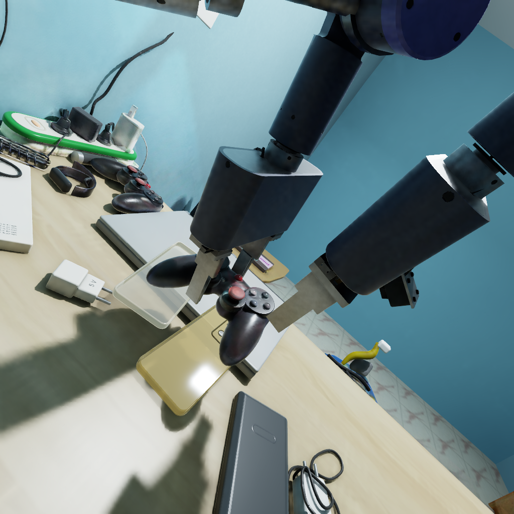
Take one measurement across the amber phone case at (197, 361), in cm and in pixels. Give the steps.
Actual size: about 8.0 cm
Edge pixels: (173, 334), (215, 382)
Size in pixels = sqrt((215 - 173)^2 + (382 - 334)^2) = 64 px
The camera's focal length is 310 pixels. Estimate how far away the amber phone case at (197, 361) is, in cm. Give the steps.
Depth = focal length * actual size / size in pixels = 310 * 8.0 / 64 = 38.8 cm
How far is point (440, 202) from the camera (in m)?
0.16
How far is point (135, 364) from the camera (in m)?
0.35
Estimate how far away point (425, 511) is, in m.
0.47
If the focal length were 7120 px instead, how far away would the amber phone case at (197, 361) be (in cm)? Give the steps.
Depth = focal length * actual size / size in pixels = 7120 * 8.0 / 64 = 890.0 cm
